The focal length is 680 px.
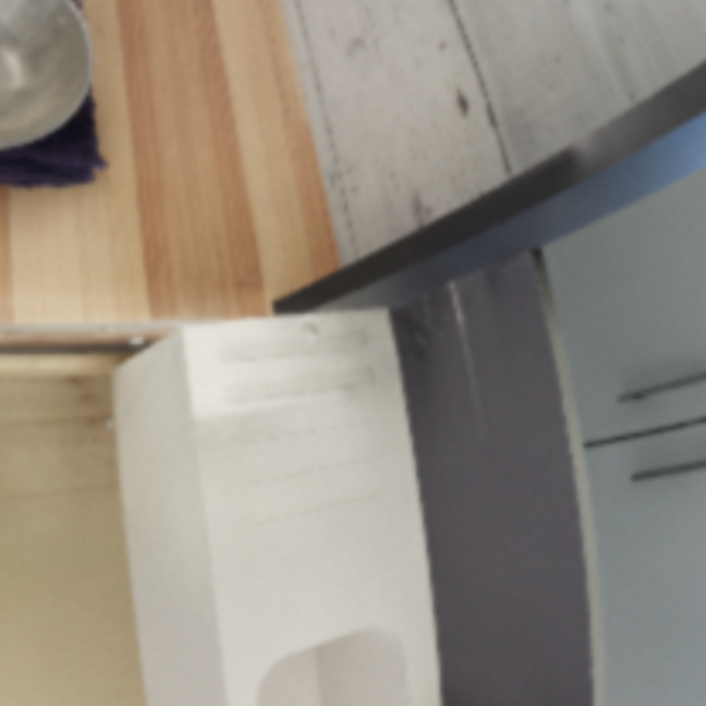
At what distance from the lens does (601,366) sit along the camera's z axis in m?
0.862

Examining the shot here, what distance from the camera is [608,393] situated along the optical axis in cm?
85.7

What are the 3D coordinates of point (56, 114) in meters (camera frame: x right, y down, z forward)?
(-0.120, -0.096, 0.246)

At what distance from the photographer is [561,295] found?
90.1cm

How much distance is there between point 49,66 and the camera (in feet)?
0.846

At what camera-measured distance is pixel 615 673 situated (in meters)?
0.851

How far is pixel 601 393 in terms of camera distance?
86.6 cm

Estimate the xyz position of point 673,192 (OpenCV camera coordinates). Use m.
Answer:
(0.392, -0.159, 0.753)

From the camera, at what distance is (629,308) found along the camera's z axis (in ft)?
2.699

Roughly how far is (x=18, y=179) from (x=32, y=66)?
0.177 ft

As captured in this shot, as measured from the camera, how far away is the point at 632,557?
837 mm

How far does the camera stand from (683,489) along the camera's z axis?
780mm

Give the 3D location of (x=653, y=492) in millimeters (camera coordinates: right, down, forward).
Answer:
(382, 193, 813)
